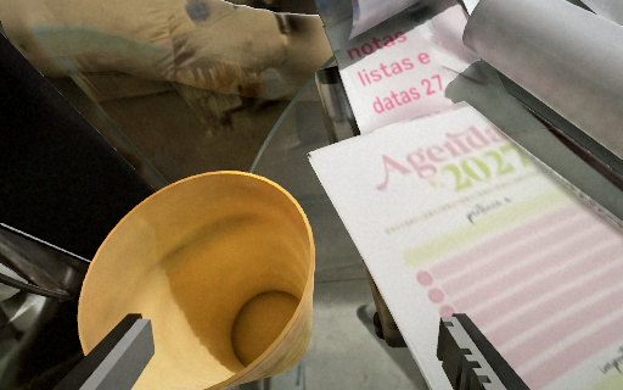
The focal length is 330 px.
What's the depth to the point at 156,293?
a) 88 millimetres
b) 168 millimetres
b
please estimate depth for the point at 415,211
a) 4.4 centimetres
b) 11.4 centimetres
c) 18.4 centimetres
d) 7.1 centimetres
c
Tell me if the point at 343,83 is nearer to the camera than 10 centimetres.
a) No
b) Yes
a
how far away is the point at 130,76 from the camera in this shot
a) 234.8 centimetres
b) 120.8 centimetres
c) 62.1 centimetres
c
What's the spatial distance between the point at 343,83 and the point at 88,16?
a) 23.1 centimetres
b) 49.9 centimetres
b
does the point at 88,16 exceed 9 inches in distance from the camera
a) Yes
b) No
a
